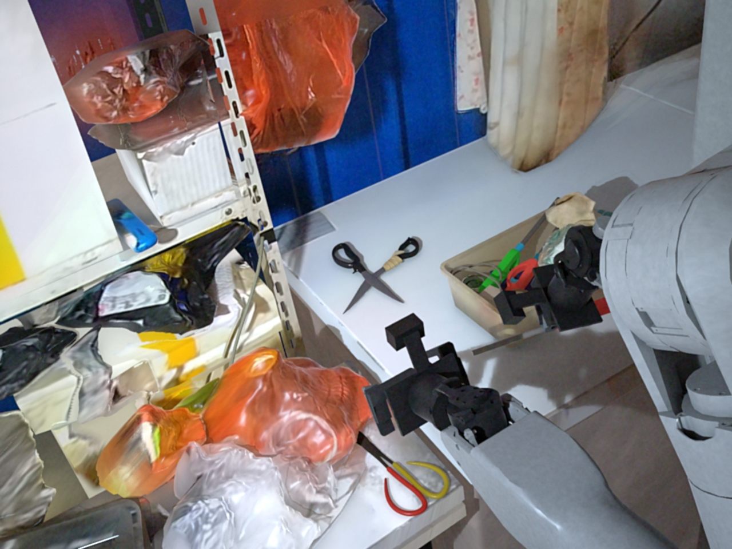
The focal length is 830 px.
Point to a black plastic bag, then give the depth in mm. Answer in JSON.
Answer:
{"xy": [165, 294], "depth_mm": 1323}

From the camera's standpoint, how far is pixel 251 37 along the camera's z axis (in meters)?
1.24

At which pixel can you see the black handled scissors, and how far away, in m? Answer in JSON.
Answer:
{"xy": [373, 279], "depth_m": 1.555}

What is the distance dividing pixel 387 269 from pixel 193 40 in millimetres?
592

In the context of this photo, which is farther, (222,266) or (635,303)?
(222,266)

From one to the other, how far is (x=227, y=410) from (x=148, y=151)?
1.341ft

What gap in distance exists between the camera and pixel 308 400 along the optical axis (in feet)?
4.13

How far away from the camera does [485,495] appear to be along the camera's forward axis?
0.88 m

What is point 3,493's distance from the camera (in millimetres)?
1376

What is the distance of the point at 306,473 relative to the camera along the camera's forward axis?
1206 millimetres

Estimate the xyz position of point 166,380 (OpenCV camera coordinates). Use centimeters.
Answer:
(-33.2, 17.6, 137.6)

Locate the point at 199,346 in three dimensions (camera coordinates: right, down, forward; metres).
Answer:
(-0.277, 0.119, 1.374)

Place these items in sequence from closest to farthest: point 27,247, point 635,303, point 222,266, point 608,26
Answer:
point 635,303, point 27,247, point 222,266, point 608,26

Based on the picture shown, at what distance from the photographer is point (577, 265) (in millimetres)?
1046

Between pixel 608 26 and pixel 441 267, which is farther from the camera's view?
pixel 608 26

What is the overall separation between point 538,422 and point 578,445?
1.97 inches

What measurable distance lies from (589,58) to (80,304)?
1.12 metres

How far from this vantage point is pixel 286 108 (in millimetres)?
1336

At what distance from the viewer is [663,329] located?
527mm

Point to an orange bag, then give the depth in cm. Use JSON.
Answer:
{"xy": [262, 396], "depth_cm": 124.9}
